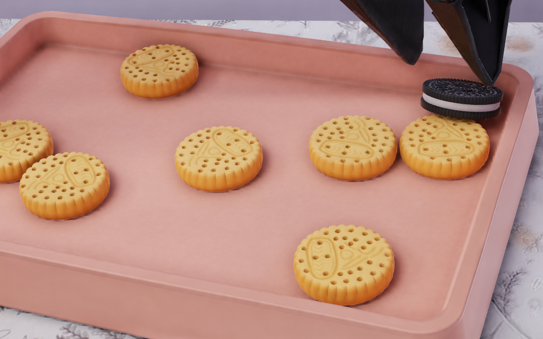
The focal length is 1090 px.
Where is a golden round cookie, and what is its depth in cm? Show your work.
Location: (376, 147)
Opposite edges: (309, 150), (397, 145)
Apparent size = sqrt((397 - 309)^2 + (150 - 145)^2) = 88 px
Real size: about 4.9 cm
Depth = focal length * real size / apparent size = 1090 * 4.9 / 88 = 60.7 cm
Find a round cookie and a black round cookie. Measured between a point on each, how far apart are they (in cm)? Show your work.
Round cookie: pixel (457, 145), depth: about 59.9 cm
Black round cookie: pixel (436, 101), depth: about 61.9 cm
Offset across the image: about 2.7 cm
Depth offset = 61.9 - 59.9 = 2.0 cm
Total distance = sqrt(offset across the image^2 + depth offset^2) = sqrt(2.7^2 + 2.0^2) = 3.4 cm
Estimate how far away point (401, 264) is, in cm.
54.5
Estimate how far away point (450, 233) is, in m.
0.561
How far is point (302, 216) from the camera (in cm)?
58.1
